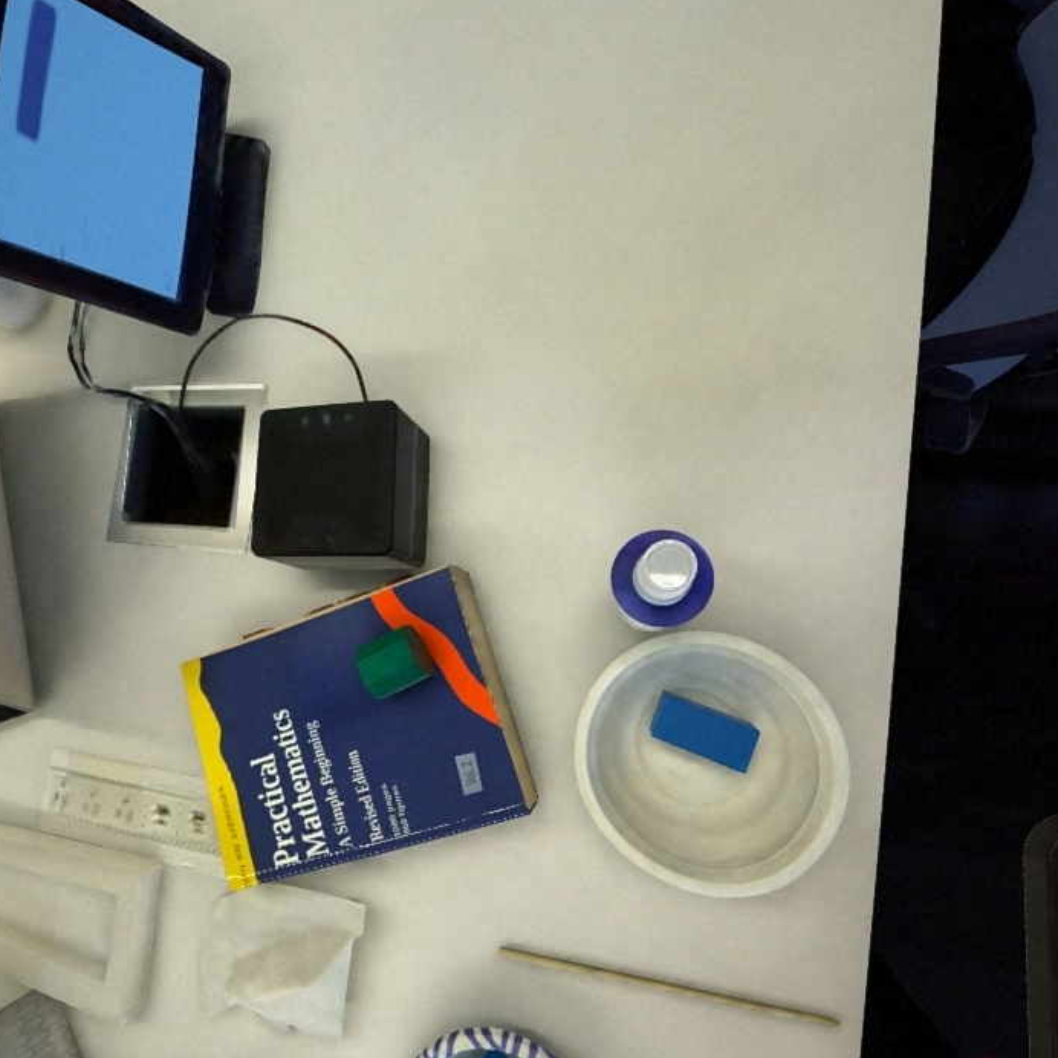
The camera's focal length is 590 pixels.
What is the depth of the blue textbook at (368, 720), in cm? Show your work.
Real span ≈ 24.7 cm
Opposite edges: (203, 764), (502, 685)
Span in pixels = √((502 - 203)² + (764 - 685)²) = 309 px
Depth = focal length · real span / span in pixels = 590 · 24.7 / 309 = 47.2 cm
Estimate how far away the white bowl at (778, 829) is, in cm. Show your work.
Real span ≈ 15.3 cm
Opposite edges: (655, 875), (768, 649)
Span in pixels = √((768 - 655)² + (875 - 649)²) = 253 px
Depth = focal length · real span / span in pixels = 590 · 15.3 / 253 = 35.7 cm
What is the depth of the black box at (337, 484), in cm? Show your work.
Real span ≈ 13.6 cm
Opposite edges: (255, 484), (429, 484)
Span in pixels = 429 - 255 = 174 px
Depth = focal length · real span / span in pixels = 590 · 13.6 / 174 = 46.1 cm
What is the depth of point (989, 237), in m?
1.062
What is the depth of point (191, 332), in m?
0.507
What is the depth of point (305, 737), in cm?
44.4
